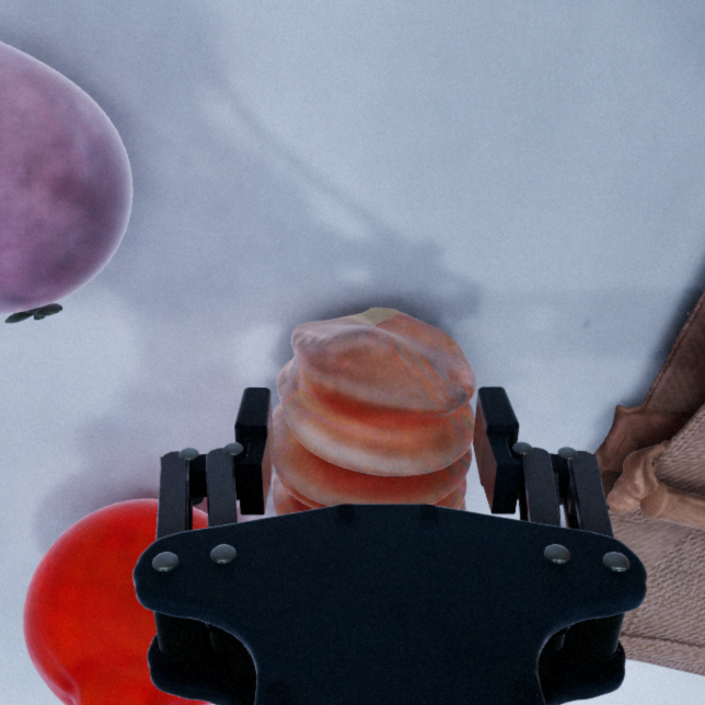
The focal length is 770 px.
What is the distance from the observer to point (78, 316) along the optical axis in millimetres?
247

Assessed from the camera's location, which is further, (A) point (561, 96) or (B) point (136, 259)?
(B) point (136, 259)

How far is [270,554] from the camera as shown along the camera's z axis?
13.9 cm

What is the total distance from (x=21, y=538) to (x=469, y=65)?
24.5 cm

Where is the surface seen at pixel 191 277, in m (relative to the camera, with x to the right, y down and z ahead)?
(-0.050, -0.023, 0.239)

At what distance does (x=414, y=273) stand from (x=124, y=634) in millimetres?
145

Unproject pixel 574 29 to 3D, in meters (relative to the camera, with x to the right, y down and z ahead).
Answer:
(0.056, -0.081, 0.198)

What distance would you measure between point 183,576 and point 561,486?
90 mm

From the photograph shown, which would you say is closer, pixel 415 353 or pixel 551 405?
pixel 415 353

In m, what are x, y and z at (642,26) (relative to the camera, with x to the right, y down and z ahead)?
(0.073, -0.082, 0.198)

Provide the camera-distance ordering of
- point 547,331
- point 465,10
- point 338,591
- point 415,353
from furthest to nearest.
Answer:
point 547,331 → point 415,353 → point 465,10 → point 338,591

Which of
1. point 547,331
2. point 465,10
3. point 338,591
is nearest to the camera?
point 338,591

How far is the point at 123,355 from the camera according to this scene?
0.840 ft

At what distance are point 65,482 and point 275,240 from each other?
13.2cm

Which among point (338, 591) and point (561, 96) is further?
point (561, 96)

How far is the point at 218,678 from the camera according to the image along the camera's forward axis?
13.9cm

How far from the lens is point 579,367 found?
26.0 cm

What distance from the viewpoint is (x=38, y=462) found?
284 millimetres

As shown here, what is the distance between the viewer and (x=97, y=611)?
0.242m

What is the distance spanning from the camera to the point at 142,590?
13.1 centimetres

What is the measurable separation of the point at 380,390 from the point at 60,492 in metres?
0.152

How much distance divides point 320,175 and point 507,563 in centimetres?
12.6

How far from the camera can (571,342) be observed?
25.4cm
